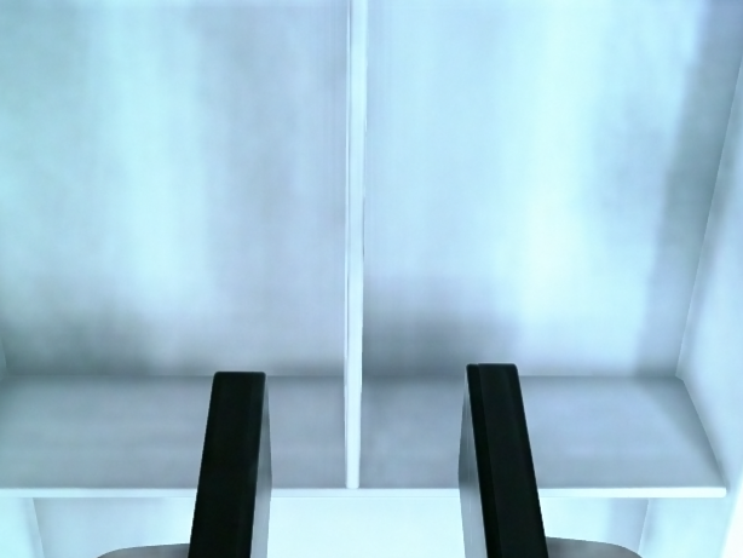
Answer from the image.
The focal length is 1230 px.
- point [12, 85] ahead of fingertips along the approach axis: 6.2cm
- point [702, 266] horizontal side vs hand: Right
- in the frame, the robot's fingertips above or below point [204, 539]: Above
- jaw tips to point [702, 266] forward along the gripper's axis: 6.1cm
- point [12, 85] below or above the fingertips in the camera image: Above
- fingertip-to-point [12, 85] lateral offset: 5.6cm left
